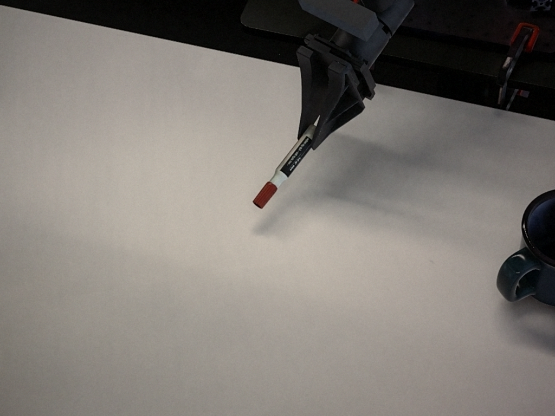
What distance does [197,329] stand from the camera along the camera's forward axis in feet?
4.063

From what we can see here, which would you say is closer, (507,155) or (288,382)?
(288,382)

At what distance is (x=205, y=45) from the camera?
2603 millimetres

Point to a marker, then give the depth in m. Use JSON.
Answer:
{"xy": [289, 164], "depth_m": 1.296}

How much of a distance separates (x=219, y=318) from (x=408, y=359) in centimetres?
21.7

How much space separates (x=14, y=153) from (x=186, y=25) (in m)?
1.307

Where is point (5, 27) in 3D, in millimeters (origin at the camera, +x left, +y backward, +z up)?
(376, -1517, 249)

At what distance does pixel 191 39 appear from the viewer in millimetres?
2616

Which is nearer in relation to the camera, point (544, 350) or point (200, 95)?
point (544, 350)

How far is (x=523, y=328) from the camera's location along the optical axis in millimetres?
1214

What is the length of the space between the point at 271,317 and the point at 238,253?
9.5 cm

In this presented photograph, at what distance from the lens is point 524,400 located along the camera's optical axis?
3.830ft

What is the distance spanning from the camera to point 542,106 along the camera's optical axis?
2440 mm

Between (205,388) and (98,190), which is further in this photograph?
(98,190)

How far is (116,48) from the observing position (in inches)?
58.37

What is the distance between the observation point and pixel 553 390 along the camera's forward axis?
117.2 centimetres

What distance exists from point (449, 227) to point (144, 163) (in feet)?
1.263

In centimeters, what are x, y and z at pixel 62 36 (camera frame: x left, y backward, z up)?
(29.4, -150.1, 23.5)
